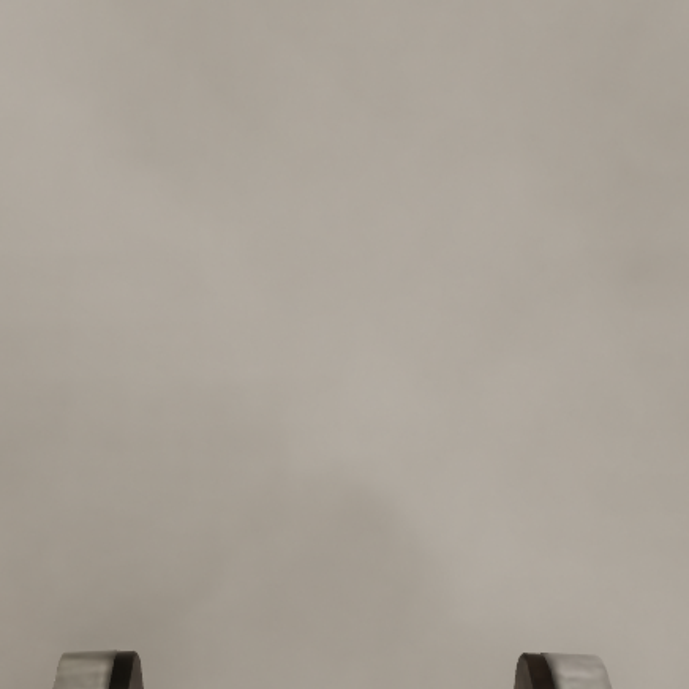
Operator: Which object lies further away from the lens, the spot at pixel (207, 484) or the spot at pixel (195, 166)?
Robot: the spot at pixel (207, 484)
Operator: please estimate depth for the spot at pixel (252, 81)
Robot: roughly 13.3 cm
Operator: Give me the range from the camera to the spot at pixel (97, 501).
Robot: roughly 16.1 cm
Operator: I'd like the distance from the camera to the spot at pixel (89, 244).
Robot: roughly 14.2 cm
